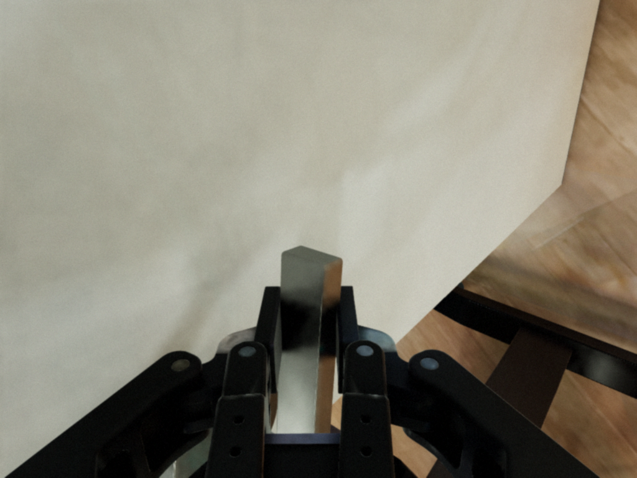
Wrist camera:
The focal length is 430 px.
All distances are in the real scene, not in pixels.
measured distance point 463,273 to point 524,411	34.6 cm
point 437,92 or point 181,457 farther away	Point 437,92
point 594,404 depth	102.5 cm
